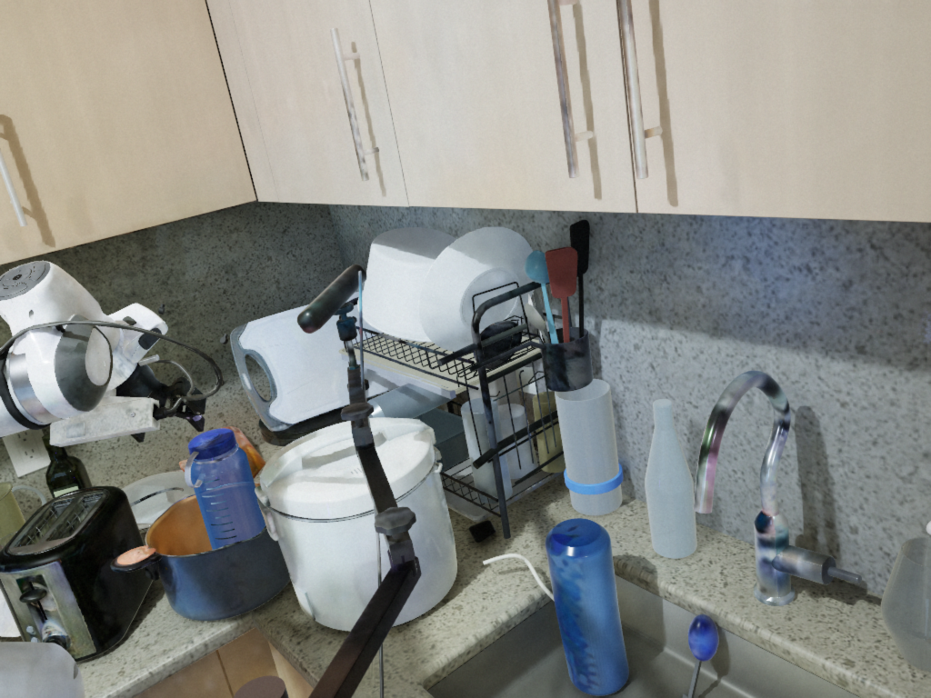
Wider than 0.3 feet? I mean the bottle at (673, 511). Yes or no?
no

